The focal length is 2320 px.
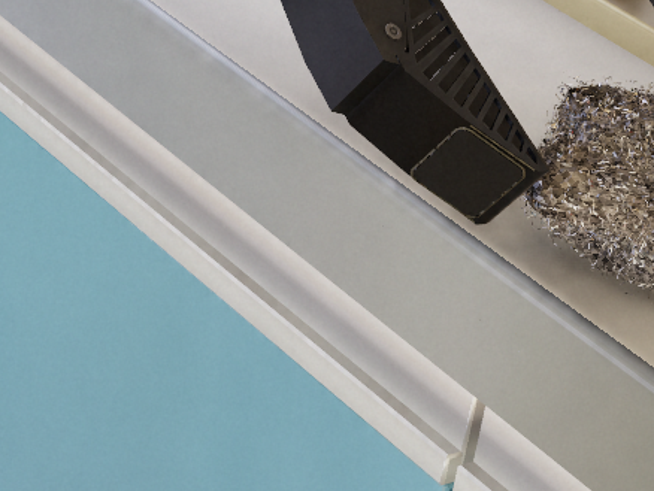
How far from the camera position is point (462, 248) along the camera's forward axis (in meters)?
0.625

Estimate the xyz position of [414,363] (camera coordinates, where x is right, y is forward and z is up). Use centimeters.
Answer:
(2.7, 71.4, -3.6)

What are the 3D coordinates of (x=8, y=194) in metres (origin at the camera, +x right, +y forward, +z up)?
(-0.122, 0.895, 0.020)

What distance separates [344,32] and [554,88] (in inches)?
6.82

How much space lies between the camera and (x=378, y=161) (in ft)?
2.160

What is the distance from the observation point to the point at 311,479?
2.498 feet

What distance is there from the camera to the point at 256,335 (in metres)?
0.774

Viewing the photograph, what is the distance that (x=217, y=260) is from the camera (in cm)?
78.6

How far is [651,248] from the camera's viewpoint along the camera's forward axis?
0.597 meters

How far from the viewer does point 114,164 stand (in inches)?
32.97

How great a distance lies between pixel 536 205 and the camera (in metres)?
0.585

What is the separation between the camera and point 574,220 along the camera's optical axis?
0.587m

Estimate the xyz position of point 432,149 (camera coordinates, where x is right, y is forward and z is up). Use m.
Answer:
(0.026, 0.575, 0.024)
